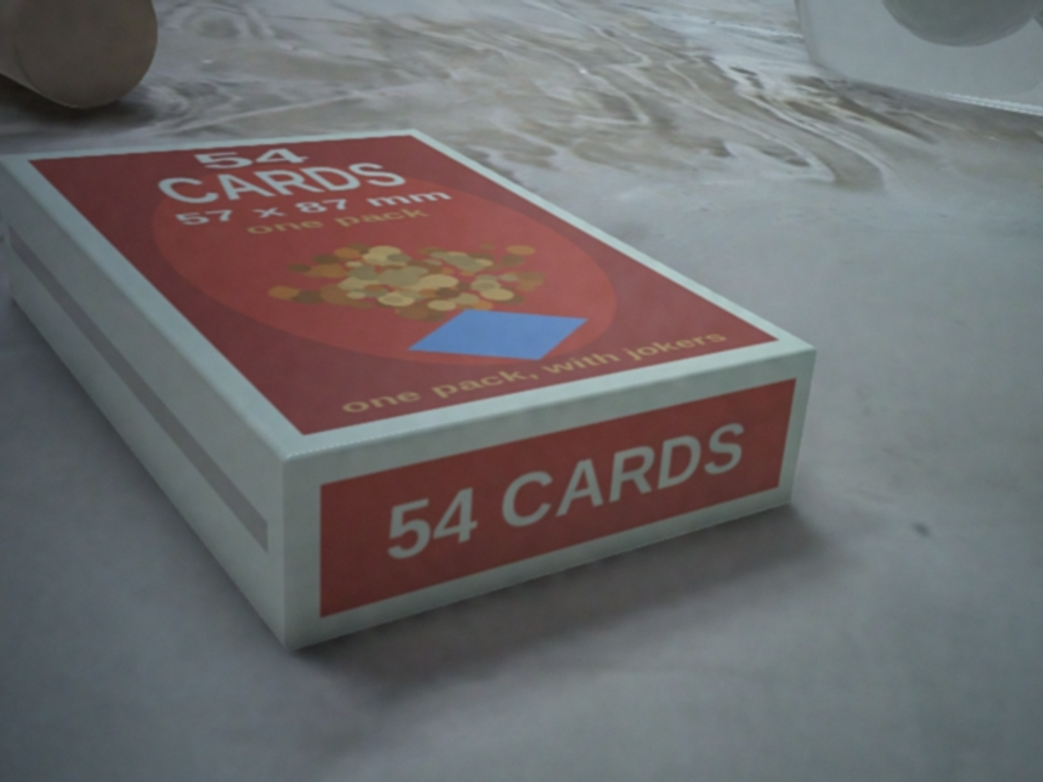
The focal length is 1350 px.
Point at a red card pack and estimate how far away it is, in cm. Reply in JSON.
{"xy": [429, 461], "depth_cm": 11.6}
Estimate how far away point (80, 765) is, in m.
0.101
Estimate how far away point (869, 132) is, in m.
0.321
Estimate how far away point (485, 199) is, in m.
0.176
